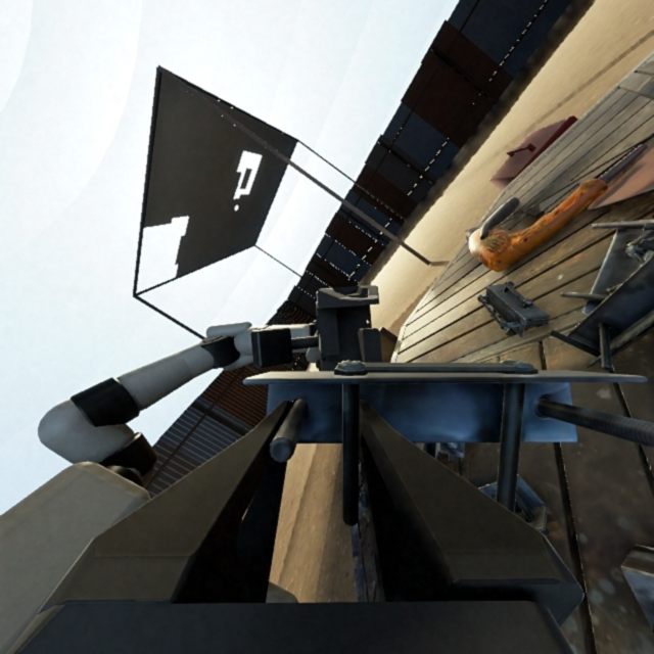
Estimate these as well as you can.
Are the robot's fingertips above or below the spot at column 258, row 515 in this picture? The robot's fingertips appear above the spot at column 258, row 515 in the picture.
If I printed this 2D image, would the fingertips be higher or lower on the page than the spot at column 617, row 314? In the 2D image, the fingertips appear lower than the spot at column 617, row 314.
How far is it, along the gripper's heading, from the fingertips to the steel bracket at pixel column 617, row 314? Only counting the approach direction, the steel bracket at pixel column 617, row 314 is forward of the fingertip plane by 149 mm.
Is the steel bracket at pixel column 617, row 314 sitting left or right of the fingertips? To grasp the steel bracket at pixel column 617, row 314, the jaws have to slide right.
